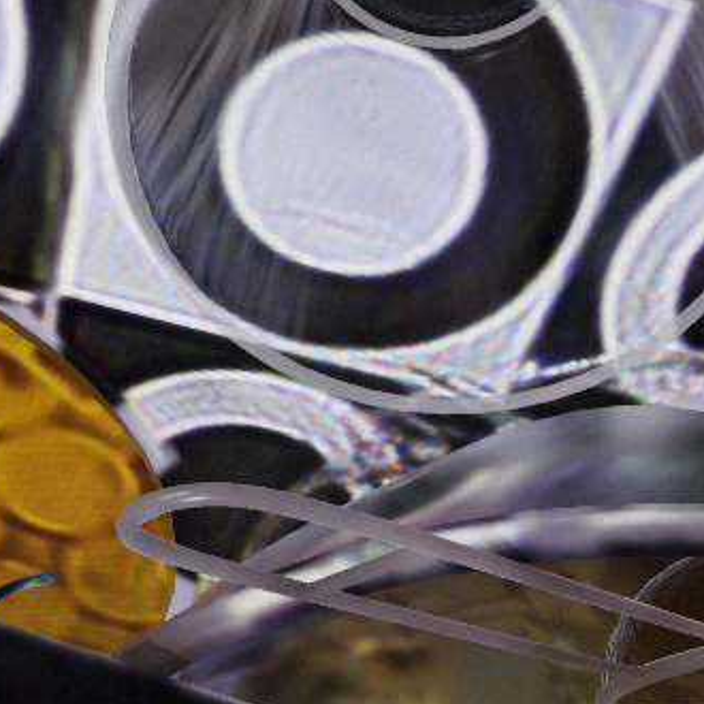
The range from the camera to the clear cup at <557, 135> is 16.7 centimetres.
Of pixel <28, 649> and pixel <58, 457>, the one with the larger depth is pixel <58, 457>.
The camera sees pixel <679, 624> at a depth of 19.1 centimetres.
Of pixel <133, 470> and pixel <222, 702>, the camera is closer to pixel <222, 702>.
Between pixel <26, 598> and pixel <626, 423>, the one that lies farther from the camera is pixel <26, 598>.
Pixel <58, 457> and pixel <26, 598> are 5.3 centimetres apart.
